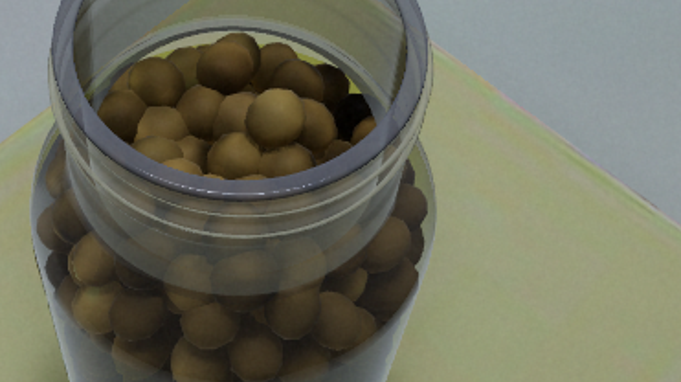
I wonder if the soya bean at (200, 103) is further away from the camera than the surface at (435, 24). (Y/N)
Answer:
N
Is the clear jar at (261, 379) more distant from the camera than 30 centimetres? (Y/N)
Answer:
N
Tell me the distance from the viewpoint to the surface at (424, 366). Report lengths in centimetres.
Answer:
19 centimetres
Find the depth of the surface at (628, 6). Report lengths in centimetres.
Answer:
23 centimetres
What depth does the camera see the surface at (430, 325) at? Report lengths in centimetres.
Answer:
19 centimetres
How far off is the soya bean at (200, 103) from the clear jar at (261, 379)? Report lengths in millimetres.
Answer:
32 millimetres
